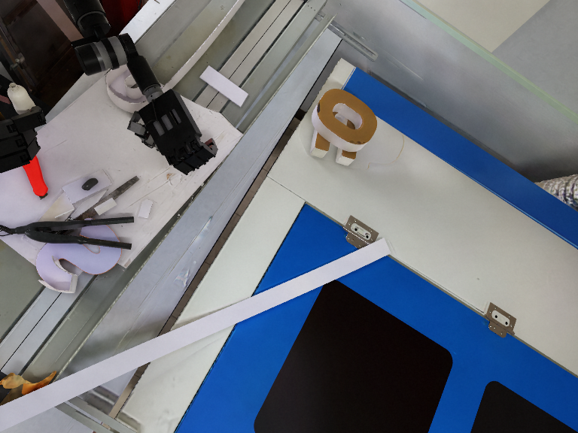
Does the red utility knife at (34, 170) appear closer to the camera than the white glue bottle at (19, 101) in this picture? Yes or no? No
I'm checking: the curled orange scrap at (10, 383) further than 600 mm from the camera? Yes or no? Yes
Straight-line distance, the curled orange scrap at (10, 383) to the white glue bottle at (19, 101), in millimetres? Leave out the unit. 611
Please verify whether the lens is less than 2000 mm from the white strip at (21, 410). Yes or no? Yes
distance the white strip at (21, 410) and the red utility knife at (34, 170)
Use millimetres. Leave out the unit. 570
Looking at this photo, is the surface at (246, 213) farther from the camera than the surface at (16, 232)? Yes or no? Yes
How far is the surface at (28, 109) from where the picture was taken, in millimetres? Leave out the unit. 890
